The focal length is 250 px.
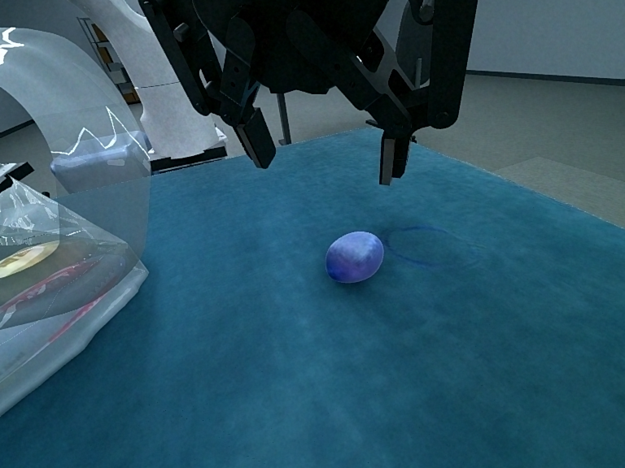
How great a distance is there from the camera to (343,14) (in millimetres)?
89

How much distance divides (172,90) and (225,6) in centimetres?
50.9

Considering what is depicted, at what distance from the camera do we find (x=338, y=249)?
9.35 inches

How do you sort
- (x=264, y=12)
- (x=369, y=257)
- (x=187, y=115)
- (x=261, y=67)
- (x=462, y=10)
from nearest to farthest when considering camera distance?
(x=462, y=10) → (x=264, y=12) → (x=261, y=67) → (x=369, y=257) → (x=187, y=115)

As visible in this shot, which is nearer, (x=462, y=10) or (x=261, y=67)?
(x=462, y=10)

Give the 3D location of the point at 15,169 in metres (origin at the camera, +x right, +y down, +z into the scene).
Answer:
(-0.726, -0.158, 0.602)

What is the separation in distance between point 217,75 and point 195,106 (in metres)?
0.024

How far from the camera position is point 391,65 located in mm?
113

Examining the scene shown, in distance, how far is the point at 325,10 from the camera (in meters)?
0.090

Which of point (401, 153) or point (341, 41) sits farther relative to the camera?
point (401, 153)

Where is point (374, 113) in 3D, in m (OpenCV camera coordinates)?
(0.029, -0.057, 0.115)

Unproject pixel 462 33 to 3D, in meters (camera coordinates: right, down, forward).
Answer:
(0.050, -0.066, 0.081)

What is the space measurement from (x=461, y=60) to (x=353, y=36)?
4.0 cm

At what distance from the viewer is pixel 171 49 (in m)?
0.125

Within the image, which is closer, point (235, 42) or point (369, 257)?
point (235, 42)

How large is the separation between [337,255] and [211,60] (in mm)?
174

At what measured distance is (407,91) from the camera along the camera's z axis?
121 mm

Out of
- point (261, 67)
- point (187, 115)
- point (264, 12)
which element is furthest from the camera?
point (187, 115)

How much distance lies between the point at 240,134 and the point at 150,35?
47.6 cm

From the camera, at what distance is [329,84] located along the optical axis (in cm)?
11.3

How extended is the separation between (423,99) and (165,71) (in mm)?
561

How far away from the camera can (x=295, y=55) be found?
0.351ft

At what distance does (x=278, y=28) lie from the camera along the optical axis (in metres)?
0.100
